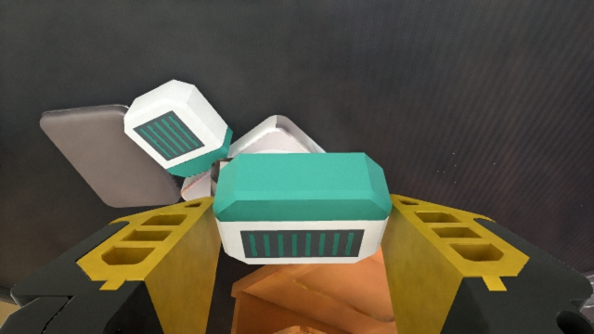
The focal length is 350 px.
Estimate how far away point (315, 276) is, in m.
0.33
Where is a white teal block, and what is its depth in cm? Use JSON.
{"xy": [323, 227], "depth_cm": 12.0}
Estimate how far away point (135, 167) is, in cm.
23.4
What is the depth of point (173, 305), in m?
0.09
